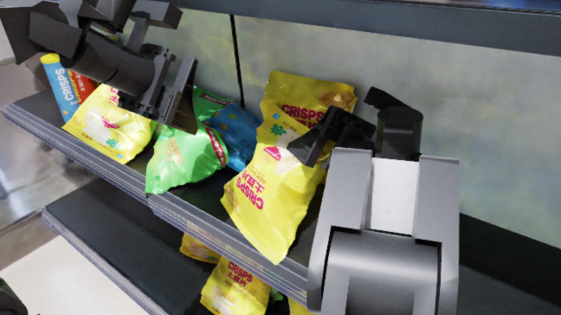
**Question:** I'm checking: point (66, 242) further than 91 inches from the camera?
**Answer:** No

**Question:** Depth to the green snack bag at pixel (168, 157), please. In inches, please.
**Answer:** The distance from the camera to the green snack bag at pixel (168, 157) is 34.5 inches.

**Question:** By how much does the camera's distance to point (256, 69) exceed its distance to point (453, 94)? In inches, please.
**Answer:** Depth-wise, point (256, 69) exceeds point (453, 94) by 10.1 inches.

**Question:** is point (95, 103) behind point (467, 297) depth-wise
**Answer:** Yes

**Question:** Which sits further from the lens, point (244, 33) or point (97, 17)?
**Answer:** Checking point (97, 17) against point (244, 33), the farther from the camera turns out to be point (244, 33).

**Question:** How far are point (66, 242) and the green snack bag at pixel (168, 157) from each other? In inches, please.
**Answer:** Between point (66, 242) and the green snack bag at pixel (168, 157), the distance is 43.6 inches.

